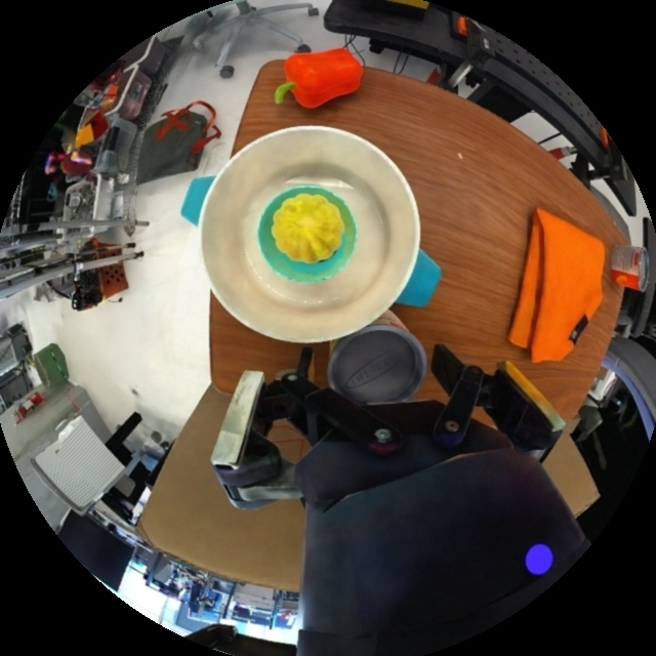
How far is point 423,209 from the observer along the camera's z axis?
0.525 feet

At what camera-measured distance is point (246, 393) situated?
9.5 cm

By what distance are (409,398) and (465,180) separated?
0.184 metres

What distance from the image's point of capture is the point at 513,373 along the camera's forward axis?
9.6cm

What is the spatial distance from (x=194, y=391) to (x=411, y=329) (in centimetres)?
131.9

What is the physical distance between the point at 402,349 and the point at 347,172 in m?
0.132

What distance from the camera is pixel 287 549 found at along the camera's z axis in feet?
0.408

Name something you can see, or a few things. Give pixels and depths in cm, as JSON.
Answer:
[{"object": "orange folded cloth", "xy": [548, 297], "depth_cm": 15.8}, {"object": "yellow toy", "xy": [308, 237], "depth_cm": 8.1}, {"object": "bag", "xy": [183, 155], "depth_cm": 62.3}, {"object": "orange-red toy pepper", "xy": [303, 76], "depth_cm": 9.2}]

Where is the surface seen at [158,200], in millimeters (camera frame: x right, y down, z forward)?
(-809, -609, 800)

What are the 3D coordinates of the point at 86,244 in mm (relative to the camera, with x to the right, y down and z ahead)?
(-1161, -402, 648)

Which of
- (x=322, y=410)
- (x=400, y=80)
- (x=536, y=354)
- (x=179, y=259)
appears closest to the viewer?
(x=322, y=410)

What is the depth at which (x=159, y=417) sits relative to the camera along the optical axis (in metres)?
1.265

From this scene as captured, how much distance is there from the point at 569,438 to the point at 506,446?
42.7 cm

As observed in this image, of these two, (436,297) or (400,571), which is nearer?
(400,571)

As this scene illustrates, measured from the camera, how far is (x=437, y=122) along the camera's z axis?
131 millimetres

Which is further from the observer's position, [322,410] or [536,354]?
[536,354]

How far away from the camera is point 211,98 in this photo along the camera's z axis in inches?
24.52

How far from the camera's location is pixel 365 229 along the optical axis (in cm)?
16.5
